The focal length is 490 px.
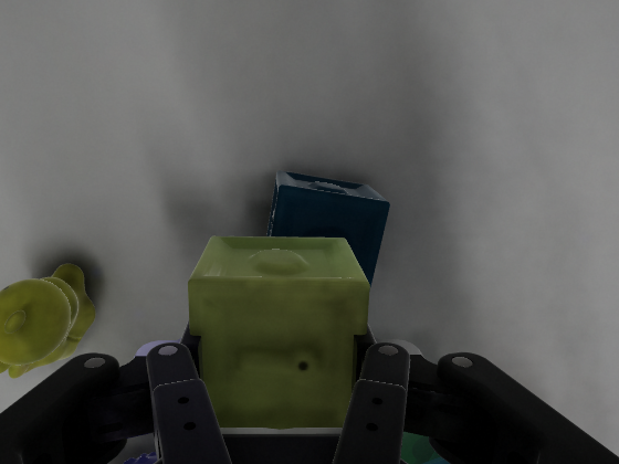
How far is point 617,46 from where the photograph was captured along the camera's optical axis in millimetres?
282

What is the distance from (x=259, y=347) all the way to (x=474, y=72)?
0.677 ft

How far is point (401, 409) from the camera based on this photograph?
0.341 feet

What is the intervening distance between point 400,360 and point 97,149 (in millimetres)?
218

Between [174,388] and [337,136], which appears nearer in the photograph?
[174,388]

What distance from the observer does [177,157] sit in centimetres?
27.7

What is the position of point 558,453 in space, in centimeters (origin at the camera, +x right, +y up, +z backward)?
(4.8, -4.3, -9.7)

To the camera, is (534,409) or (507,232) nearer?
(534,409)

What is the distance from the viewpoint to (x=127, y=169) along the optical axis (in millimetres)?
276

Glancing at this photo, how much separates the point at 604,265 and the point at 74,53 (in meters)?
0.332

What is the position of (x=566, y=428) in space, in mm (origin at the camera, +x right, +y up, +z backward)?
(54, -41, -105)

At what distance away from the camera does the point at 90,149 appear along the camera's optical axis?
27.2cm

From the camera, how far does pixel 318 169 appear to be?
0.285m

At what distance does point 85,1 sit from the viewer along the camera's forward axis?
253 mm

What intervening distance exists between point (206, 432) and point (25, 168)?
24.0cm

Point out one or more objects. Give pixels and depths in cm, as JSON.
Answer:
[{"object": "yellow toy", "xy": [24, 314], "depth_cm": 21.5}]

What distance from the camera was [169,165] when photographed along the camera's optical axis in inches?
10.93

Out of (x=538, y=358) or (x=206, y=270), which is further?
(x=538, y=358)
